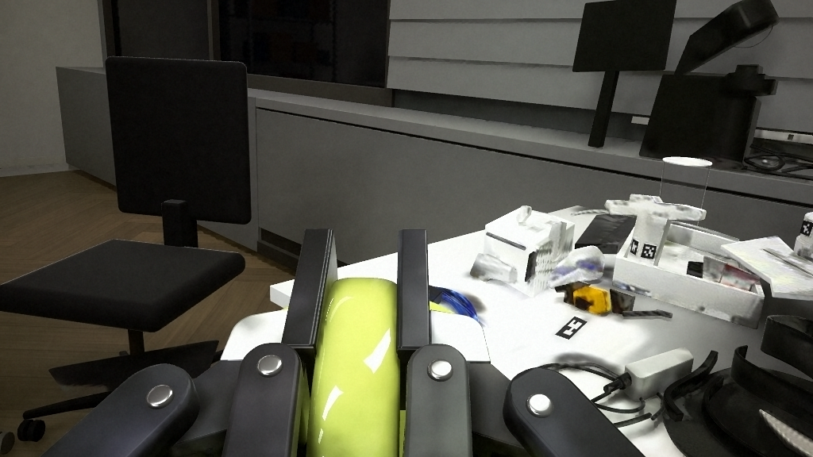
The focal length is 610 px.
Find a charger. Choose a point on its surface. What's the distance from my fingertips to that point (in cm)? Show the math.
Where the fingertips would meet: at (367, 258), depth ≈ 15.3 cm
Charger: at (648, 376), depth ≈ 57.1 cm
Forward = object depth − fingertip depth = 57.1 − 15.3 = 41.8 cm
Right of the fingertips ≈ 23.8 cm
Down from the fingertips ≈ 13.2 cm
Distance = √(forward² + right² + down²) = √(41.8² + 23.8² + 13.2²) = 49.9 cm
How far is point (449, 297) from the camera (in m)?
0.789
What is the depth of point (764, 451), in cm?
50.6
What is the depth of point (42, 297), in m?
1.365
